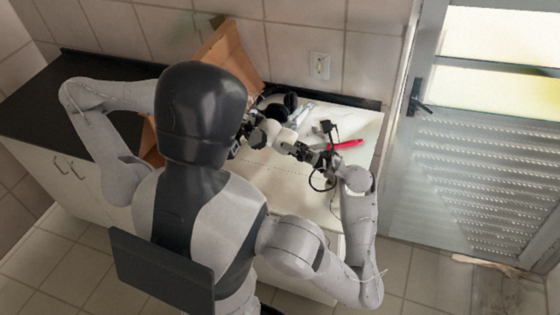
Query: Is the camera more than 0.7m away from the black headphones near [284, 109]? Return JSON.
Result: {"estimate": true}
Query: How far back is point [507, 288] relative to the light switch near [319, 59], as seen by the camera? (in m) Return JSON.
Result: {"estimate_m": 0.45}
Query: distance from camera to point [139, 108]? (in m) Return JSON.
Result: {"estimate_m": 1.09}
